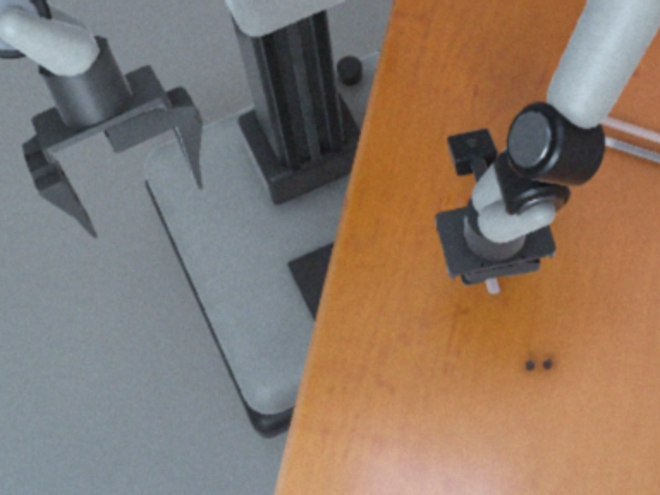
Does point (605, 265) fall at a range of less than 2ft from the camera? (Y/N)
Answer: N
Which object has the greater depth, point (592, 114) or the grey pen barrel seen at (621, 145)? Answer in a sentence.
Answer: Given point (592, 114) and the grey pen barrel seen at (621, 145), the farther one from the lens is the grey pen barrel seen at (621, 145).
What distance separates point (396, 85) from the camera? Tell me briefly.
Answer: The image puts point (396, 85) at a depth of 4.8ft.
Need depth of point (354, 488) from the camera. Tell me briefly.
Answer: The depth of point (354, 488) is 4.2ft.
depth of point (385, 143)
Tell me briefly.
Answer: Point (385, 143) lies at roughly 4.7ft from the camera.
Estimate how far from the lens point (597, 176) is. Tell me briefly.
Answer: The camera depth at point (597, 176) is 4.6ft.
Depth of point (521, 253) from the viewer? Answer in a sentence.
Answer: Seen from the camera, point (521, 253) lies at a depth of 4.1ft.
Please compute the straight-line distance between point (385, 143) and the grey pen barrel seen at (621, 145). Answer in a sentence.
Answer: Point (385, 143) and the grey pen barrel seen at (621, 145) are 0.8ft apart.
